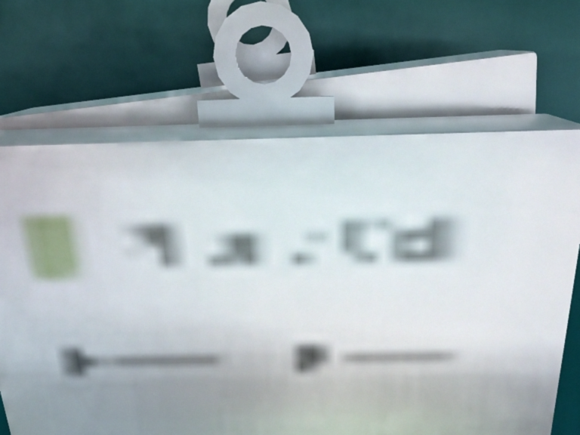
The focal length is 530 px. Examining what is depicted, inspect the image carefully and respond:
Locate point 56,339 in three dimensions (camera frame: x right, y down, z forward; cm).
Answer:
(-3.2, 1.6, 7.1)

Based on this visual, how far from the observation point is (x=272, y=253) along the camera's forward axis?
6.6 centimetres

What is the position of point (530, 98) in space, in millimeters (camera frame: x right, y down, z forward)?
(33, -16, 73)

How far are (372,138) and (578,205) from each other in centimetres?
2.6

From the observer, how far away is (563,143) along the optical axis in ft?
0.20

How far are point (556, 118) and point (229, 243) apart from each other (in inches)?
1.76

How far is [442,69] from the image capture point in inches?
2.83

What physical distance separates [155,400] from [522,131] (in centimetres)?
6.0

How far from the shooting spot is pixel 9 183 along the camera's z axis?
0.06 metres

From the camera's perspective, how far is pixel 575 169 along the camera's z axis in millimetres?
62

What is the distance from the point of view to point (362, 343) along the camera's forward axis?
0.230 ft

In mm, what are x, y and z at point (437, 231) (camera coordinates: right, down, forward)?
(18, 2, 65)

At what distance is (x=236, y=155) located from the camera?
6.2 centimetres

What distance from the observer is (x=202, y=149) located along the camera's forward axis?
0.204ft

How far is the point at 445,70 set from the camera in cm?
7.2

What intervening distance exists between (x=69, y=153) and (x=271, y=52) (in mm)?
34

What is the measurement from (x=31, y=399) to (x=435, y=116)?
0.228 ft

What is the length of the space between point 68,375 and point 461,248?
0.182ft
